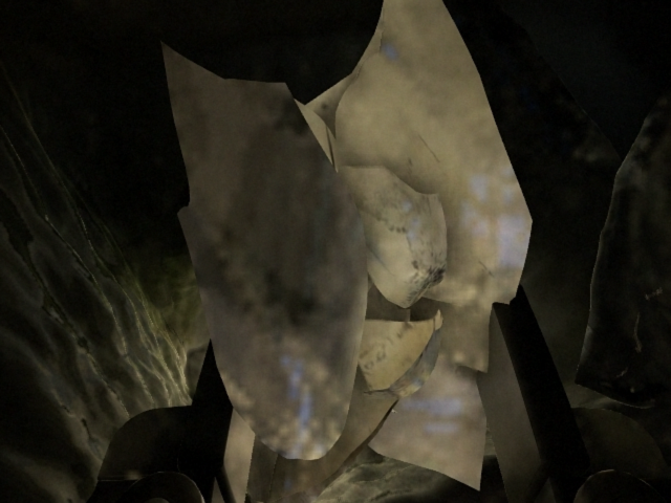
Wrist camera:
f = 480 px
Does the surface at <564, 22> sit beyond the 0.2 meters mark from the camera? Write 1 for yes and 0 for no. Answer: 1
Work out how far the surface at <79, 414> is from the camera's viewpoint. Give it in m. Answer: 0.259
Distance from camera to the surface at <123, 77>: does it exceed 0.7 meters? Write 1 for yes and 0 for no. Answer: 0
I need to know which is nearer the camera, the surface at <338, 156> or the surface at <107, 110>. Answer: surface at <338, 156>
How far off is the surface at <79, 414> from the surface at <246, 287>, in m? Answer: 0.250
Need depth of the surface at <246, 287> from the camera. Give it in m. Answer: 0.061
